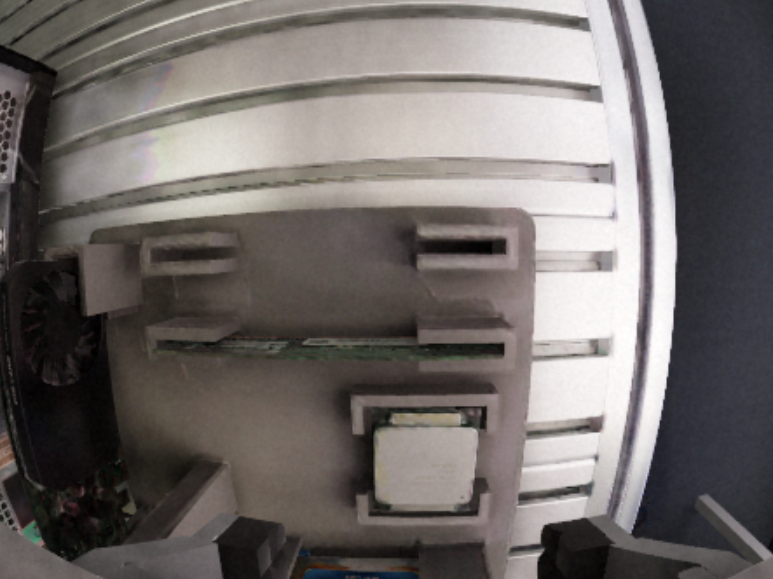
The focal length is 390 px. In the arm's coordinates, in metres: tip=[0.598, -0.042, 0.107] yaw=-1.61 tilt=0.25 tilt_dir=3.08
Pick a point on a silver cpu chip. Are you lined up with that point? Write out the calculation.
Silver cpu chip: at (421, 440)
Spot straight below the gripper: (413, 421)
Offset right in the image ≈ 0.003 m
Offset up in the image ≈ -0.008 m
Image right, in the arm's axes = (cos(yaw), sin(yaw)) = (cos(-1.61), sin(-1.61)) = (-0.039, -0.999)
Image up, in the arm's axes = (-sin(yaw), cos(yaw)) = (0.999, -0.039)
Move = offset right · image right + offset up · image up = 0.003 · (-0.039, -0.999) + (-0.008) · (0.999, -0.039) = (-0.008, -0.003) m
New position = tip + move = (0.598, -0.042) + (-0.008, -0.003) = (0.590, -0.045) m
Length of the move = √((-0.008)² + (-0.003)²) = 0.009 m
Lined up (within 0.02 m)? 0.009 < 0.02, so yes
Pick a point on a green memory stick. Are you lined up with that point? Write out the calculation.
Green memory stick: at (360, 351)
Spot straight below the gripper: (413, 421)
Offset right in the image ≈ -0.019 m
Offset up in the image ≈ 0.031 m
Image right, in the arm's axes = (cos(yaw), sin(yaw)) = (cos(-1.61), sin(-1.61)) = (-0.039, -0.999)
Image up, in the arm's axes = (-sin(yaw), cos(yaw)) = (0.999, -0.039)
Move = offset right · image right + offset up · image up = -0.019 · (-0.039, -0.999) + 0.031 · (0.999, -0.039) = (0.032, 0.018) m
New position = tip + move = (0.598, -0.042) + (0.032, 0.018) = (0.630, -0.024) m
Length of the move = √(0.032² + 0.018²) = 0.037 m
Lined up (within 0.02 m)? 0.037 ≥ 0.02, so no
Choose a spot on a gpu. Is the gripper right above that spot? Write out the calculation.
Gpu: at (61, 494)
Spot straight below the gripper: (413, 421)
Offset right in the image ≈ -0.151 m
Offset up in the image ≈ -0.033 m
Image right, in the arm's axes = (cos(yaw), sin(yaw)) = (cos(-1.61), sin(-1.61)) = (-0.039, -0.999)
Image up, in the arm's axes = (-sin(yaw), cos(yaw)) = (0.999, -0.039)
Move = offset right · image right + offset up · image up = -0.151 · (-0.039, -0.999) + (-0.033) · (0.999, -0.039) = (-0.027, 0.152) m
New position = tip + move = (0.598, -0.042) + (-0.027, 0.152) = (0.571, 0.110) m
Length of the move = √((-0.027)² + 0.152²) = 0.154 m
Lined up (within 0.02 m)? 0.154 ≥ 0.02, so no
